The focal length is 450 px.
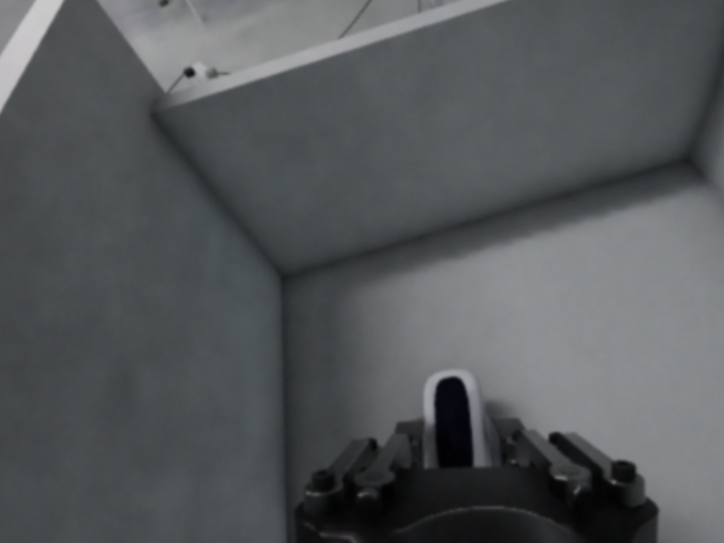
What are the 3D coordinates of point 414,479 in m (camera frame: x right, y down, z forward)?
(0.017, 0.061, 0.123)

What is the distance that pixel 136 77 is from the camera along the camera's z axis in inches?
10.23

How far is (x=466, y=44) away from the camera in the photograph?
23.8cm

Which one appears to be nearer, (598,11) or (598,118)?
(598,11)

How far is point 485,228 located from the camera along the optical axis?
323 mm

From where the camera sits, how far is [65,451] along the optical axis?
0.469ft

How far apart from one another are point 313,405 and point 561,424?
15.0cm

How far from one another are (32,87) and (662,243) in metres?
0.323

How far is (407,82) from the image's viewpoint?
0.252 metres

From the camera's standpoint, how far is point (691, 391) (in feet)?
0.680

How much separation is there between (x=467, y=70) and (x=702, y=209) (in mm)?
183

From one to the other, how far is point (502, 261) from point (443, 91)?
0.375 ft

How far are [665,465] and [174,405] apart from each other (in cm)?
23.1

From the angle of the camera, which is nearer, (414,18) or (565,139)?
(414,18)

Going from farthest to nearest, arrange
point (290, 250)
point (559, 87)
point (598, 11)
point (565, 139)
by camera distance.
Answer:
point (290, 250) > point (565, 139) > point (559, 87) > point (598, 11)

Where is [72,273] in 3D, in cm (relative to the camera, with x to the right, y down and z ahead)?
(-9.4, 0.3, 17.2)

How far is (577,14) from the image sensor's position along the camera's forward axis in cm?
22.9

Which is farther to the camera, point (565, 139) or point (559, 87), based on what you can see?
point (565, 139)

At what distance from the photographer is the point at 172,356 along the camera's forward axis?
205 millimetres

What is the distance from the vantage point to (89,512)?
142 millimetres

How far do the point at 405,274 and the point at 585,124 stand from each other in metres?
0.154

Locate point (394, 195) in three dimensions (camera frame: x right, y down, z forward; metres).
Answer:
(0.028, -0.049, 0.308)

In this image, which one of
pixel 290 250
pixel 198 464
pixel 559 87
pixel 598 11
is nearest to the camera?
pixel 198 464
